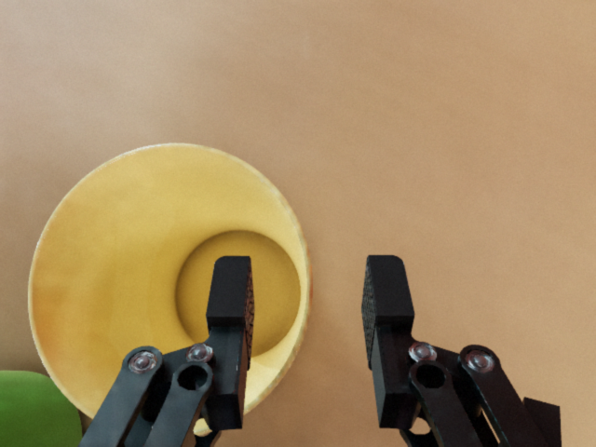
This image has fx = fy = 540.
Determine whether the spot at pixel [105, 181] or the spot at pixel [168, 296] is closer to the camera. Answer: The spot at pixel [105, 181].
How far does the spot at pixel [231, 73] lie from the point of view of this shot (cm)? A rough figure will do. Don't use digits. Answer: Twenty-three centimetres.
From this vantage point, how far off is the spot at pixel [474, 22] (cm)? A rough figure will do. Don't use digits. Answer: Twenty-two centimetres.
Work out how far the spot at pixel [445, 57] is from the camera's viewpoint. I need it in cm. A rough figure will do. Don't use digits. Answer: Twenty-two centimetres.
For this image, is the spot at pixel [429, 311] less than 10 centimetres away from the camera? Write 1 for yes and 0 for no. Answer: 0
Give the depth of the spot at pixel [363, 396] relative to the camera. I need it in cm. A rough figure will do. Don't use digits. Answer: Twenty-one centimetres.
